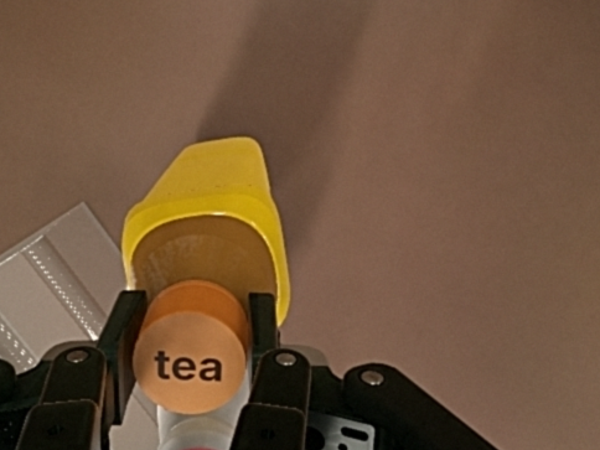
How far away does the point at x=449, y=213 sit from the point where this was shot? About 40.2 cm
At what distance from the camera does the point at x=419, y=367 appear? About 44.2 cm
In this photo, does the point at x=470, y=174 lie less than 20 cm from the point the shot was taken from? No
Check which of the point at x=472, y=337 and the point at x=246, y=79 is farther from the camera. The point at x=472, y=337
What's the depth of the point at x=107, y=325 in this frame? About 13.3 cm
